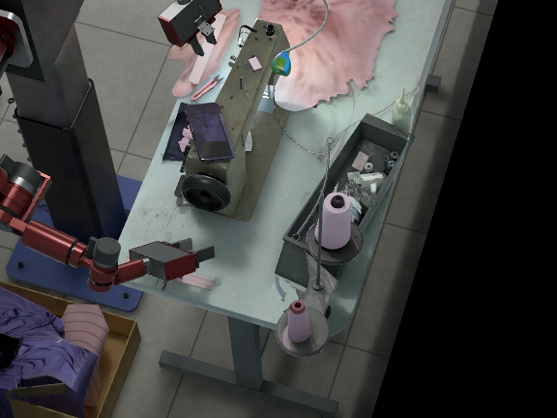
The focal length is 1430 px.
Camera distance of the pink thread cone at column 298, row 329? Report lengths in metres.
The pink thread cone at column 298, row 329 sits 3.15 meters from the camera.
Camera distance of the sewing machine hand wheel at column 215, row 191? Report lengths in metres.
The sewing machine hand wheel at column 215, row 191 sits 3.24 meters from the camera.
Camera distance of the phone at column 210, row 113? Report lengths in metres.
The phone at column 210, row 113 sits 3.30 meters from the camera.
